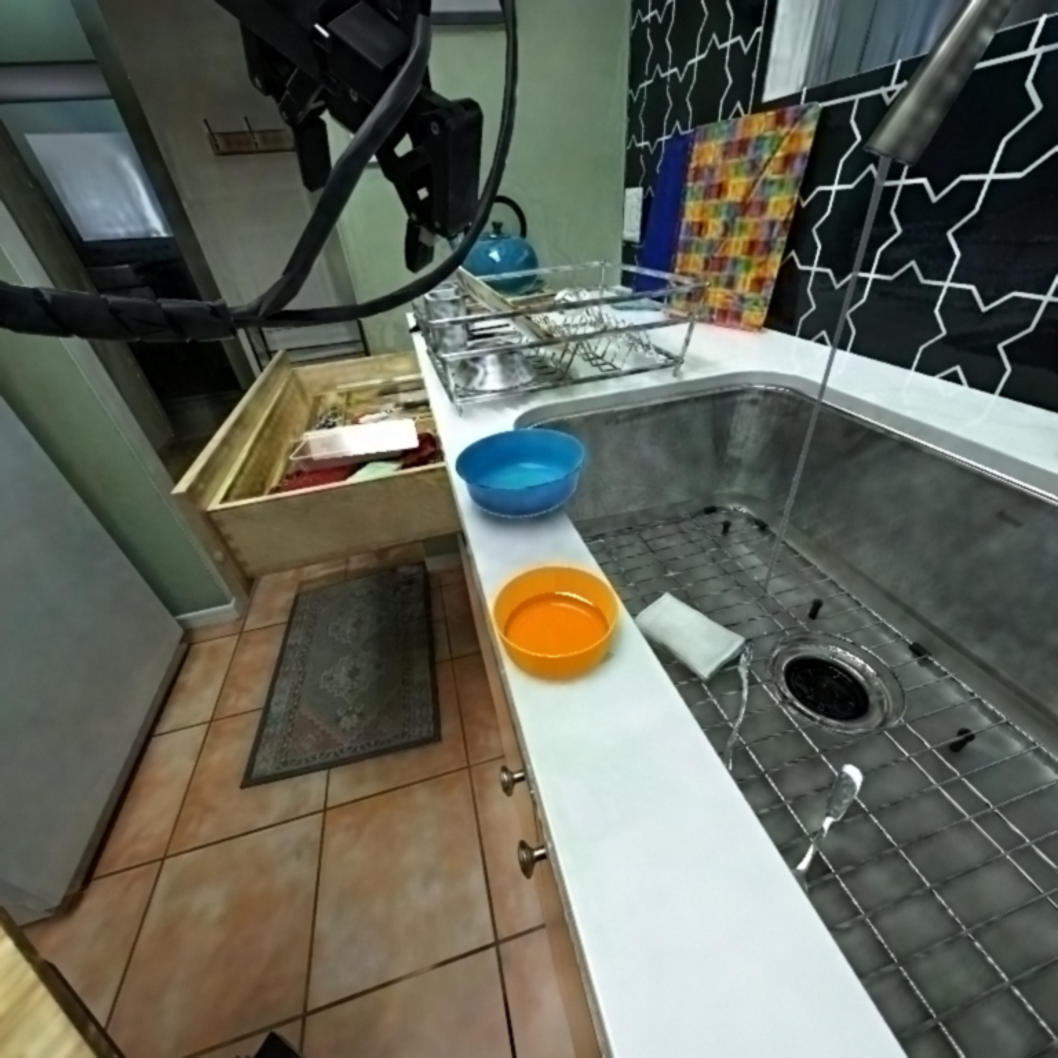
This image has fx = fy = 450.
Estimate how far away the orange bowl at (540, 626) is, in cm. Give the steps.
Physical size ≈ 7.2 cm
Opposite edges: (493, 623), (615, 623)
Size in pixels = 615 - 493 = 122 px
Depth = focal length * physical size / size in pixels = 450 * 7.2 / 122 = 26.6 cm
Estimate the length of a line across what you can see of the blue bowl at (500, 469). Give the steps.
Physical size ≈ 10.6 cm
Opposite edges: (456, 472), (578, 472)
Size in pixels = 578 - 456 = 122 px
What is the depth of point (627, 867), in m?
0.19
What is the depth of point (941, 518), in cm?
49.1
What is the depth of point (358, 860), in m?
1.00
